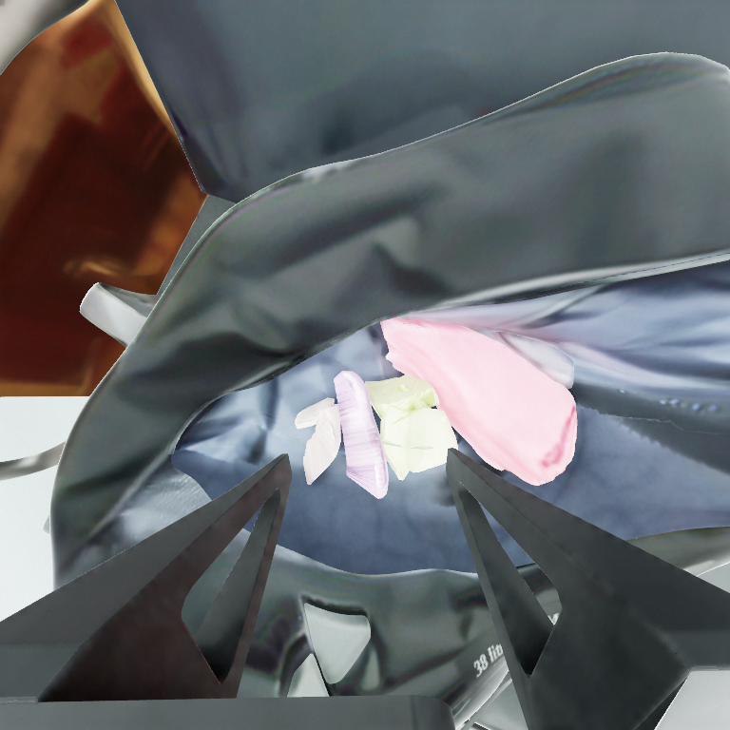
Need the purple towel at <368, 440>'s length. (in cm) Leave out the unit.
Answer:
11.2
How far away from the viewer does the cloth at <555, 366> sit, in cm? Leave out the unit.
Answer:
21.8
